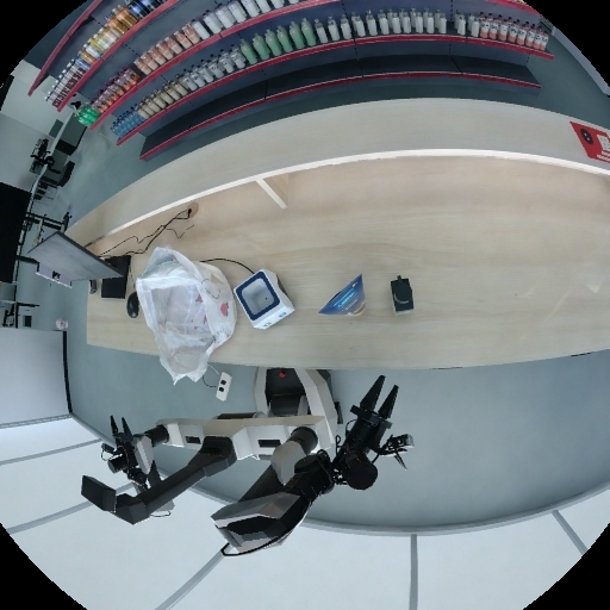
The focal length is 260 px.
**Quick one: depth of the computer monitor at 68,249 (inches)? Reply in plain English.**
Depth: 21.5 in.

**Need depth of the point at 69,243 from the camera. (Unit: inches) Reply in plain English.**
I'd say 20.0 in.

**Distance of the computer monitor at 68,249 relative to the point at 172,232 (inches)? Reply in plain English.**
Roughly 14.6 in in a straight line.

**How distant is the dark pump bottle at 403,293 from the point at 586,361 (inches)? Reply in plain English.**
That's roughly 76.1 in.

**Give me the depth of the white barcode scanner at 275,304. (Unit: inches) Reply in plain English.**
That's 22.6 in.

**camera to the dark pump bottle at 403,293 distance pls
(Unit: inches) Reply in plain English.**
Roughly 16.4 in.

